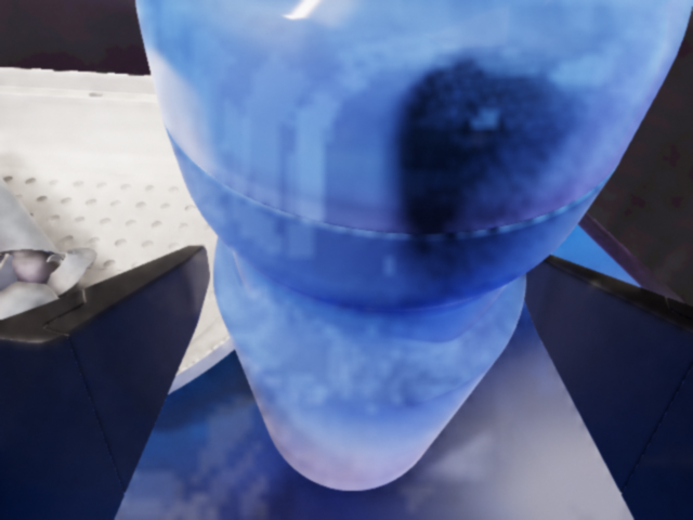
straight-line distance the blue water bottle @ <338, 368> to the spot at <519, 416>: 15.5 cm
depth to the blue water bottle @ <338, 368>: 7.3 cm
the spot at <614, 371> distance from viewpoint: 8.0 cm
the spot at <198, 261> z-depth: 10.3 cm
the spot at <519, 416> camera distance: 19.3 cm
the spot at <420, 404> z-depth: 8.0 cm
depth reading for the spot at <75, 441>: 6.3 cm
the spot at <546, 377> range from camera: 20.5 cm
